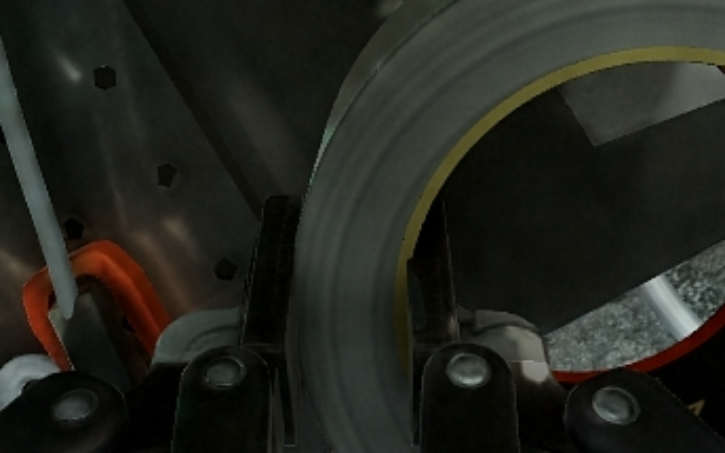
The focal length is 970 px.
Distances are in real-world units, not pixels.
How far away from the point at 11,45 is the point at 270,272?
10.3 cm

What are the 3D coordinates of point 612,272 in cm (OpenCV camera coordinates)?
(6.0, 1.1, 23.5)

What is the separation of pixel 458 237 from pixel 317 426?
6.0 cm

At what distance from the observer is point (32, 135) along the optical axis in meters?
0.22

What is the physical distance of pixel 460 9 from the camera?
0.14 m

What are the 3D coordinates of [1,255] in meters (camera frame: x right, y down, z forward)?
(-0.083, 0.007, 0.225)

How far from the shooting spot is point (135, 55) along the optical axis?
213mm

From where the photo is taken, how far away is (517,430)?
120mm

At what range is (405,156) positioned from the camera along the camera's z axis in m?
0.14

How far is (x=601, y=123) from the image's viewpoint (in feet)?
0.74

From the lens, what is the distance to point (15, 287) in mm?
227

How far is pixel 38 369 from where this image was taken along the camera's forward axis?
22.9 centimetres

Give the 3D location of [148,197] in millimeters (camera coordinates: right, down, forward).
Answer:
(-48, -7, 221)

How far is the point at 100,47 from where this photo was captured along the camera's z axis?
21.3 centimetres
